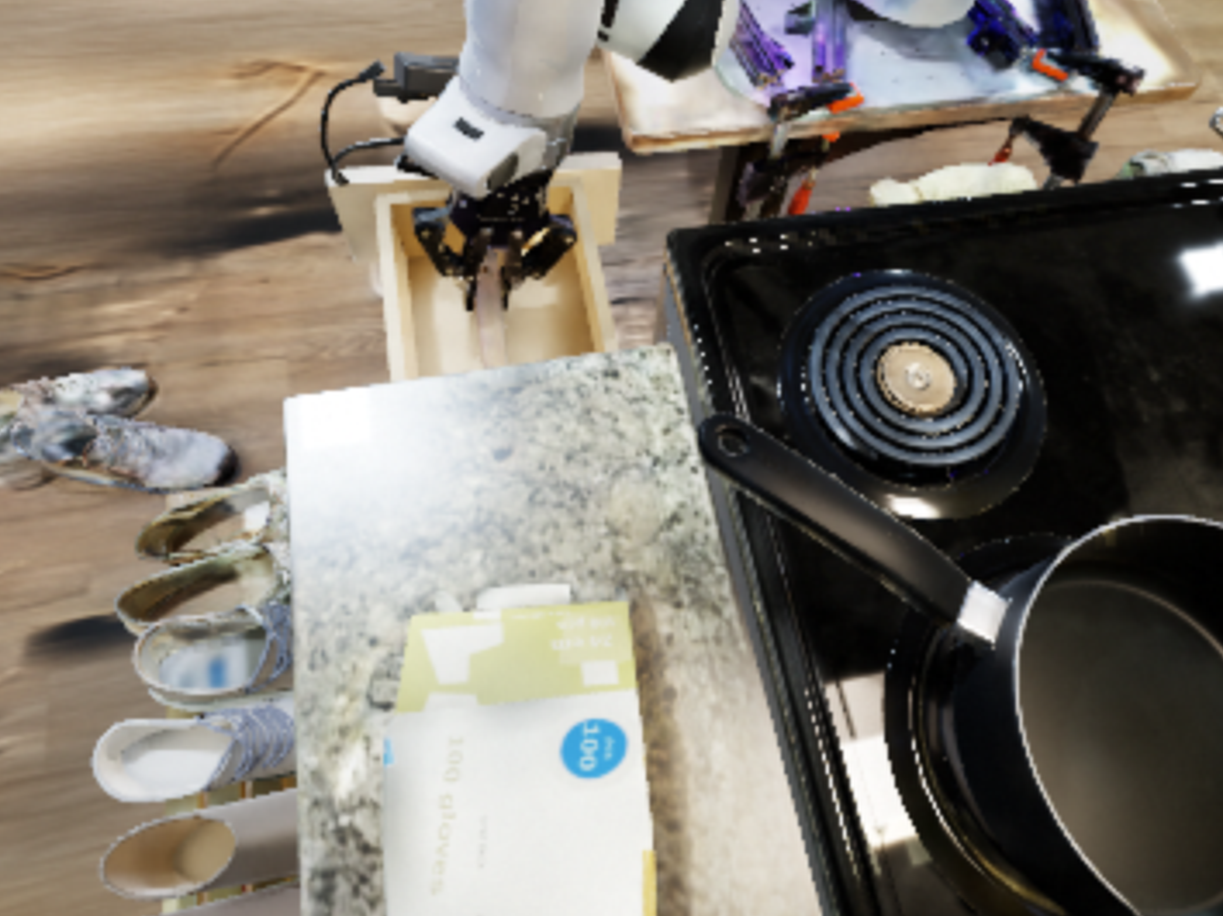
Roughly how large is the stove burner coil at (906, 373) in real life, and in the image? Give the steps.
Actual size ≈ 14.2 cm
Edges: (839, 306), (986, 452)
Size in pixels = sqrt((986 - 839)^2 + (452 - 306)^2) = 207 px
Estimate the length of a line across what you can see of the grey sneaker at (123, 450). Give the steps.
Actual size ≈ 11.1 cm
Edges: (118, 487), (128, 422)
Size in pixels = sqrt((128 - 118)^2 + (487 - 422)^2) = 66 px
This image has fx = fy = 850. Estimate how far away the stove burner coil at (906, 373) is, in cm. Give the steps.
Distance = focal length * actual size / size in pixels = 850 * 14.2 / 207 = 58.3 cm
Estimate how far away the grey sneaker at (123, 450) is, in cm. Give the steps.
Distance = focal length * actual size / size in pixels = 850 * 11.1 / 66 = 143.0 cm
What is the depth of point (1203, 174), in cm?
69.8
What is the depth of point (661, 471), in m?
0.602
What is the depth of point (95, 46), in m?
1.805
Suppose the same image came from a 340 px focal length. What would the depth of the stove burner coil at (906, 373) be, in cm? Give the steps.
Distance = focal length * actual size / size in pixels = 340 * 14.2 / 207 = 23.3 cm
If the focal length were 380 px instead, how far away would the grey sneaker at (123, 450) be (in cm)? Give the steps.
Distance = focal length * actual size / size in pixels = 380 * 11.1 / 66 = 63.9 cm
